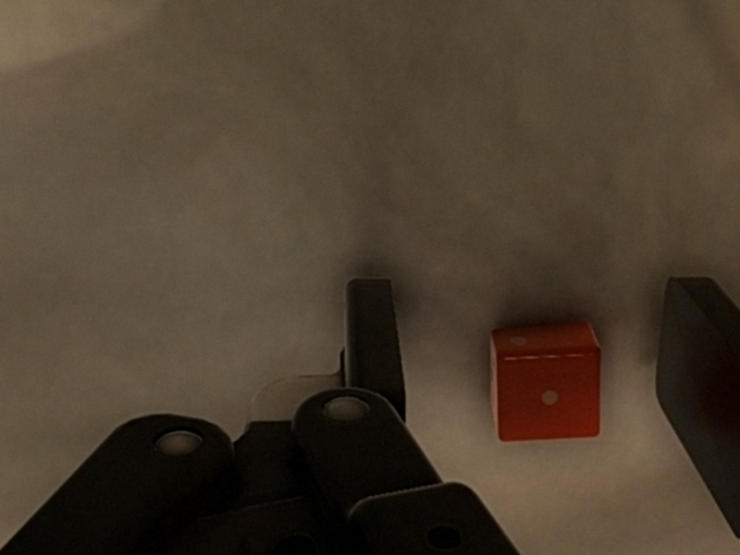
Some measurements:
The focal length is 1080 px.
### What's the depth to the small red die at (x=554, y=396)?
About 16.9 centimeters.

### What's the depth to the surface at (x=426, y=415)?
About 18.9 centimeters.

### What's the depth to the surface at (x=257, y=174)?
About 16.5 centimeters.

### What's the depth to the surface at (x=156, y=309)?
About 18.1 centimeters.

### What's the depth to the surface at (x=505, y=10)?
About 16.2 centimeters.

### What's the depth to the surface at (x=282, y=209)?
About 16.7 centimeters.

